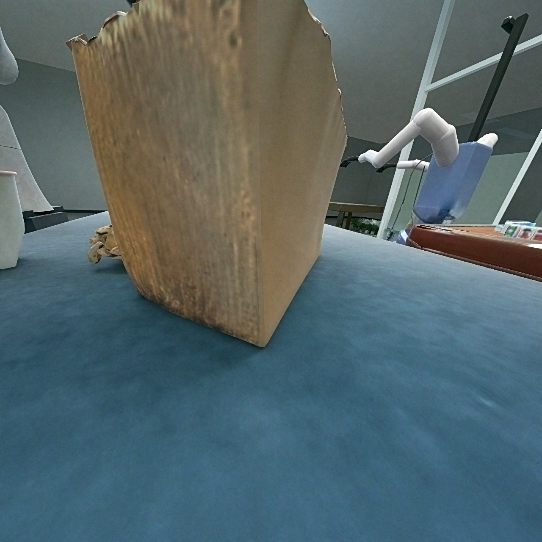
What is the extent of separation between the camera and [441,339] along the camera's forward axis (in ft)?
0.43

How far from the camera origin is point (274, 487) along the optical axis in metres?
0.06

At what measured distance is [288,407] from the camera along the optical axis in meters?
0.08

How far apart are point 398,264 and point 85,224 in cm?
62.1

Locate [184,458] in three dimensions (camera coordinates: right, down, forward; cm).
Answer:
(-3.1, 6.7, 6.6)

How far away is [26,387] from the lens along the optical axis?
84mm

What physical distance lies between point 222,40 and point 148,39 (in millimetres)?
38

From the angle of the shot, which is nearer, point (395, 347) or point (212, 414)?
point (212, 414)

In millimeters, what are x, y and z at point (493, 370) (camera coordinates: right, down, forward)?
(133, 60, 110)

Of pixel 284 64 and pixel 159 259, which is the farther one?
pixel 159 259

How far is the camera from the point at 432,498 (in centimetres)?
6.0

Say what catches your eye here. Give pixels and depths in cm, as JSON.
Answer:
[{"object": "cardboard box", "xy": [259, 127], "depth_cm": 7.0}]

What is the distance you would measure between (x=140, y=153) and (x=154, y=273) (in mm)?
75

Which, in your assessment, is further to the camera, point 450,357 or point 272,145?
point 450,357

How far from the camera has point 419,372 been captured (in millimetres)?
105

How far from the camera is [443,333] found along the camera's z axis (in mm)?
139

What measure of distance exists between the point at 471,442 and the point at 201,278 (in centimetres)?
14.9

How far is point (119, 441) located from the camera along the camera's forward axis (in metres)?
0.07
